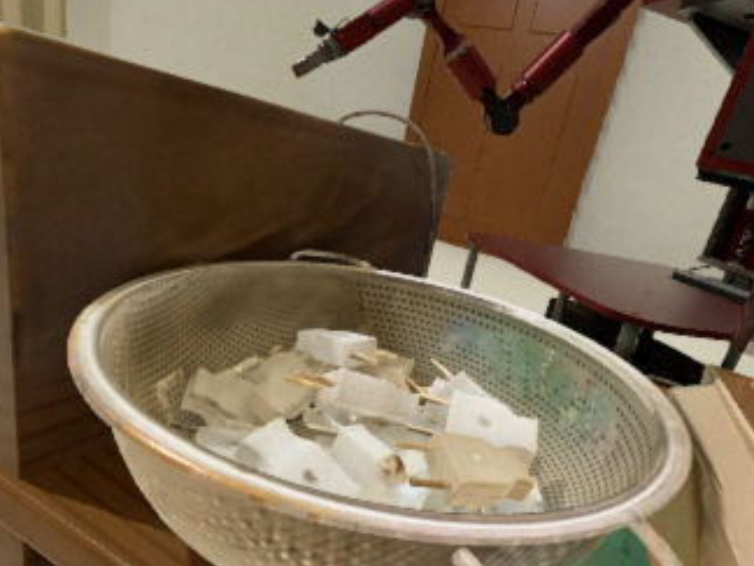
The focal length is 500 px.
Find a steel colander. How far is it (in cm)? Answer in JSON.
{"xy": [608, 471], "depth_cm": 22.9}
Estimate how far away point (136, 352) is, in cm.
22.5
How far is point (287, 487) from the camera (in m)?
0.12
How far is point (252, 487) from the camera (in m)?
0.11
